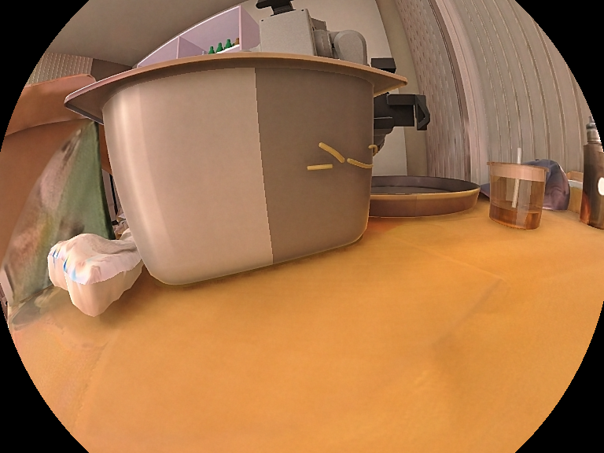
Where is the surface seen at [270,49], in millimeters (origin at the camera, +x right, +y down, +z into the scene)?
(-105, -596, 547)

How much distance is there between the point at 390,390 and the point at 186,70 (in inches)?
7.28

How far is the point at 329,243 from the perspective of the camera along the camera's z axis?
171 mm

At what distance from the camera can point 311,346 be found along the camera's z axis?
8.3 cm

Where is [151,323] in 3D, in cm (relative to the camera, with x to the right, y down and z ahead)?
(-9.1, 5.8, 9.7)

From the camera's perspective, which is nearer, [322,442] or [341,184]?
[322,442]

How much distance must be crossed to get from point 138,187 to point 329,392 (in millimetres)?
146

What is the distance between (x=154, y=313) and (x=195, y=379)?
0.067 meters

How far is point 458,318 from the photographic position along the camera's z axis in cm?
8.0

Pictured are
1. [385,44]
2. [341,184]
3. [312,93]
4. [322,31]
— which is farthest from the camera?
[385,44]

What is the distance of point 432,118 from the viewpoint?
862 mm

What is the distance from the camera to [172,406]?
50 mm

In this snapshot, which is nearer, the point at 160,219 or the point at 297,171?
the point at 160,219

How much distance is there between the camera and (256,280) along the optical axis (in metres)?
0.146

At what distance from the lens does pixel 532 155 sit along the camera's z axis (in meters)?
0.340

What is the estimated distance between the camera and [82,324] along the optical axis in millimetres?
82

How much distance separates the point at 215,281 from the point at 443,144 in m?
1.074

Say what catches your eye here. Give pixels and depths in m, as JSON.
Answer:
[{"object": "crumpled white cloth", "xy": [89, 288], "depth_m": 0.081}, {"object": "dark brown round tray", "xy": [383, 196], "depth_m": 0.246}, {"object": "plastic cup", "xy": [523, 212], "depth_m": 0.151}, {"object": "stainless steel pan", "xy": [185, 201], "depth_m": 0.118}]
